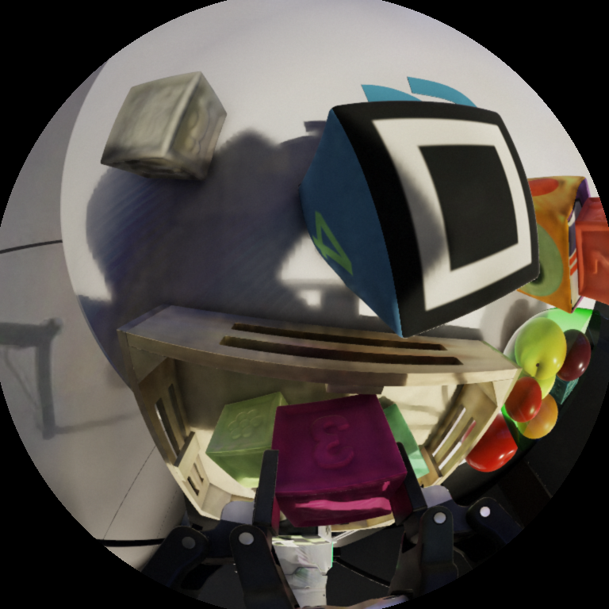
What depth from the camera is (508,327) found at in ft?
0.487

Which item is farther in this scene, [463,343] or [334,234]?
[463,343]

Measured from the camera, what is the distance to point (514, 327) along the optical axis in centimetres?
14.9

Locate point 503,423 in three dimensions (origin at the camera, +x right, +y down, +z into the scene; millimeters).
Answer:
(217, 130, 138)

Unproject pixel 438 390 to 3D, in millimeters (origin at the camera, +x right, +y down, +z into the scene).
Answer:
(121, 78, 159)

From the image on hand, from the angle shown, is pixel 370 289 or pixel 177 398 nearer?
pixel 370 289

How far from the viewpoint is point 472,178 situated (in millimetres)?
45

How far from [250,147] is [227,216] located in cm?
4.9

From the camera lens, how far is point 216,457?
11.3 cm

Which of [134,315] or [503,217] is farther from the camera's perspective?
[134,315]

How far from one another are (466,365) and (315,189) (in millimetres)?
135

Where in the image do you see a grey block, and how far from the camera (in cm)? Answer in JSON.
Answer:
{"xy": [181, 140], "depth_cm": 7.6}

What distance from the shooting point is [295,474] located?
6.8 cm

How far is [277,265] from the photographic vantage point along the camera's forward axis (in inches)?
5.33

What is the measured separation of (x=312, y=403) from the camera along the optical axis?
106mm

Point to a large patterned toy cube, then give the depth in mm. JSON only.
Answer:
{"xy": [464, 223], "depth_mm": 49}

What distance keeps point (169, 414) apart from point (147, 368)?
2.77 inches

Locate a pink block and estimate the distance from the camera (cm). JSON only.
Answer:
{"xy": [353, 480], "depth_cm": 5.9}

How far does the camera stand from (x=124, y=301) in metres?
0.143

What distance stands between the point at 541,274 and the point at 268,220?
7.74 inches
